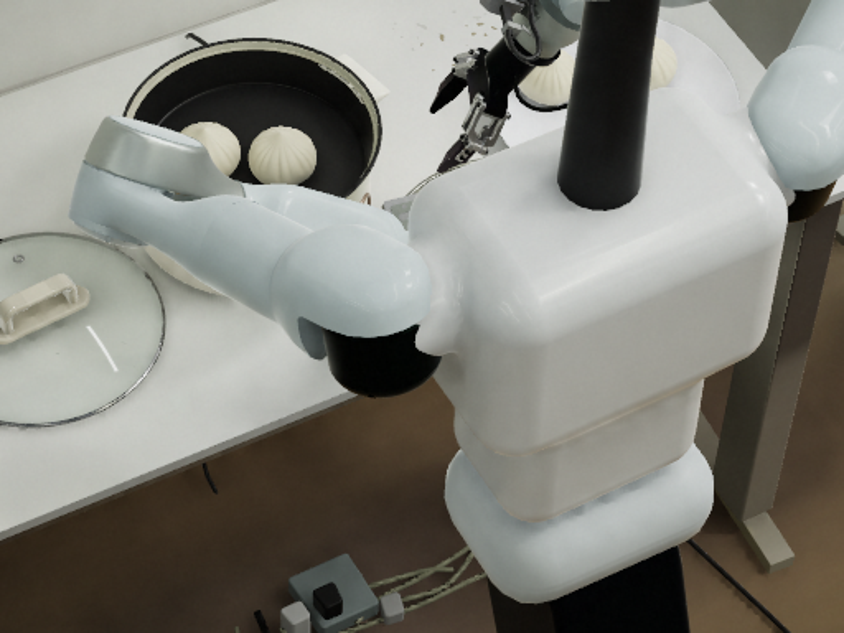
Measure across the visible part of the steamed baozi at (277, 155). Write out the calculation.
Real size ≈ 7.6 cm
Edges: (249, 155), (316, 155)
Size in pixels = 316 − 249 = 67 px
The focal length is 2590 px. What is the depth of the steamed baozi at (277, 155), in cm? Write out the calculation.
Distance = focal length × real size ÷ size in pixels = 2590 × 7.6 ÷ 67 = 293.8 cm
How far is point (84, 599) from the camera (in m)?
3.58
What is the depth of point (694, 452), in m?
2.57
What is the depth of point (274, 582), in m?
3.61
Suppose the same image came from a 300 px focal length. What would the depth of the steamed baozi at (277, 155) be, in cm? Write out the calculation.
Distance = focal length × real size ÷ size in pixels = 300 × 7.6 ÷ 67 = 34.0 cm
